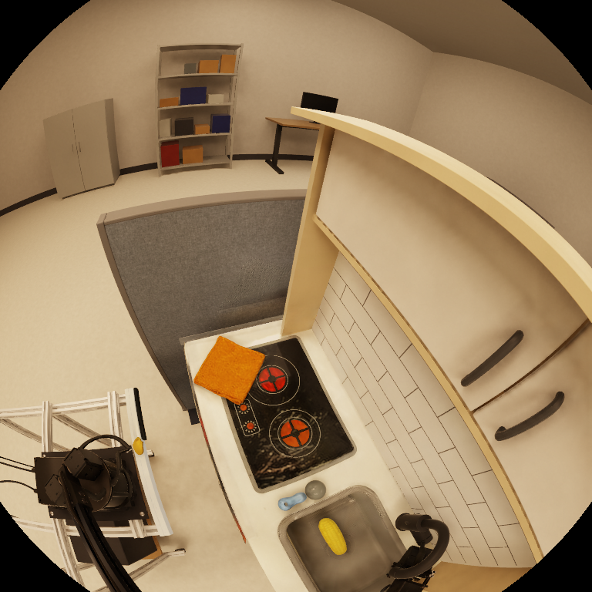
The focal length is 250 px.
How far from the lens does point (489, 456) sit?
0.128 m

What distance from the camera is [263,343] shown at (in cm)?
50.4

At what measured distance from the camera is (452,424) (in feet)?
0.750

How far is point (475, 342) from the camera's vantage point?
144 millimetres

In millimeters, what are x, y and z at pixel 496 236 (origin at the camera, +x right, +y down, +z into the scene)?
(126, -38, 117)

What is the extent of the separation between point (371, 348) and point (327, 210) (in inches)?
8.35

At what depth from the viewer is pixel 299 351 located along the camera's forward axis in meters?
0.502

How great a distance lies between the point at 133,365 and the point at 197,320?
75.1cm

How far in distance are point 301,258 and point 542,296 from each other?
32.2 centimetres

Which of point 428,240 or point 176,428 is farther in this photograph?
point 176,428

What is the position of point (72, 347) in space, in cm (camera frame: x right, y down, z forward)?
(-129.2, 29.7, 100.6)

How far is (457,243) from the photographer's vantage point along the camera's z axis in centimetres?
14.7

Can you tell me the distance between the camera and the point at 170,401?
0.975 meters

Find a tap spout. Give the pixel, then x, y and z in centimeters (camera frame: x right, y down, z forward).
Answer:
(442, 533), at (19.0, 30.9, 17.4)

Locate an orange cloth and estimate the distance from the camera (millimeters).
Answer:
(229, 380), 422 millimeters

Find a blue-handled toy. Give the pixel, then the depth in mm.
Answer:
(315,491), 304 mm

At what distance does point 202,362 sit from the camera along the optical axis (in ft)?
1.482

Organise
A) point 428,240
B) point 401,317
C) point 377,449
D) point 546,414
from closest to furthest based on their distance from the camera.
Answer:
point 546,414
point 428,240
point 401,317
point 377,449

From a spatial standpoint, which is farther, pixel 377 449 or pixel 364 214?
pixel 377 449

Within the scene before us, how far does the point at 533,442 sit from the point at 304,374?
406mm

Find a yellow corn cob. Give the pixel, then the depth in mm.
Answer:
(336,541), 271 mm
